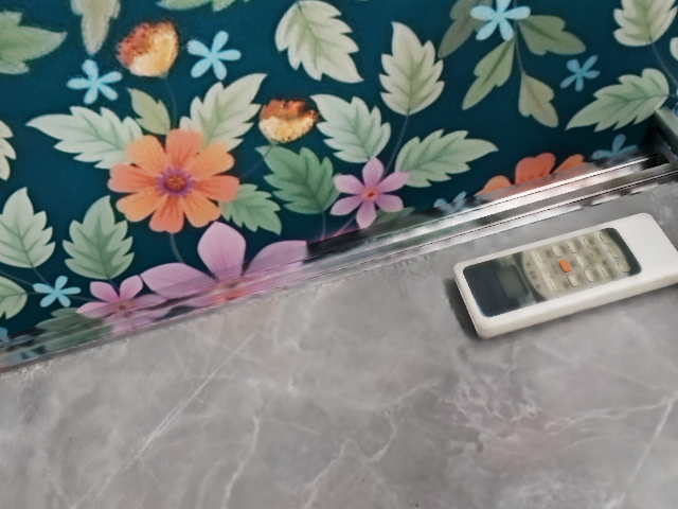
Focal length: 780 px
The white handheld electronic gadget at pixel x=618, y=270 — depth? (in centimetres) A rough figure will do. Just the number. 48
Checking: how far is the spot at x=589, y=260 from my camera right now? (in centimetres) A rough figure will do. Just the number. 49
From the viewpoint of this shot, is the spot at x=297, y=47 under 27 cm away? no
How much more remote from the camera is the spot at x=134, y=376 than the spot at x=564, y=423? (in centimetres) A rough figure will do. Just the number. 8
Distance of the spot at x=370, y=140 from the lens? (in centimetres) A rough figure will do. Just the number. 56
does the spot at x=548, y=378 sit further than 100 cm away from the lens no
